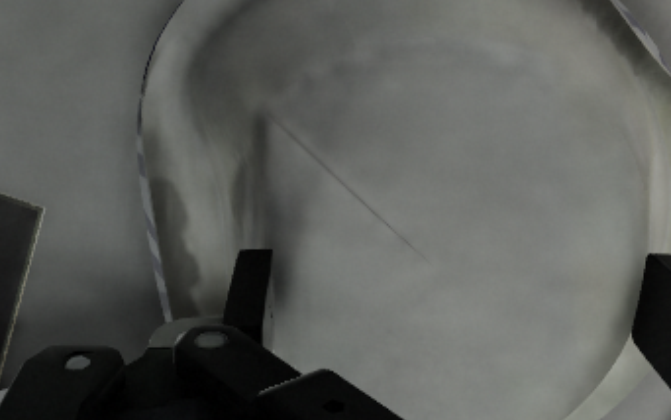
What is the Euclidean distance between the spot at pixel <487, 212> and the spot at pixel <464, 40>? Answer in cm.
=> approx 3.5 centimetres
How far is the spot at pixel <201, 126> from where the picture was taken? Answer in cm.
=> I'd say 17.9 centimetres.
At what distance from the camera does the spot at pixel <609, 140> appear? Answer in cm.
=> Looks like 15.1 centimetres.
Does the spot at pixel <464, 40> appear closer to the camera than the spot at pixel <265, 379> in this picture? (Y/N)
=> N.
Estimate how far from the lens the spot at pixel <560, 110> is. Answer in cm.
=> It's 14.8 centimetres away.
